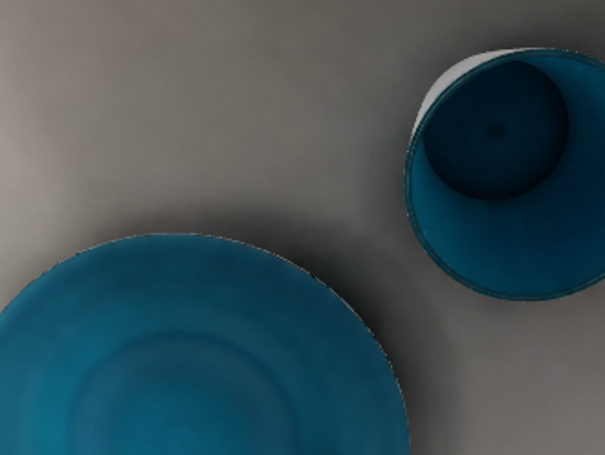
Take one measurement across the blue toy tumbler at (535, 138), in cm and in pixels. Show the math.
Physical size ≈ 4.1 cm
Endpoints: (535, 48), (535, 300)
Size in the image = 300 - 48 = 252 px
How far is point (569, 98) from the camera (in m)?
0.236
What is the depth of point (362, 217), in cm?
25.6
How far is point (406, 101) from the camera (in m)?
0.247
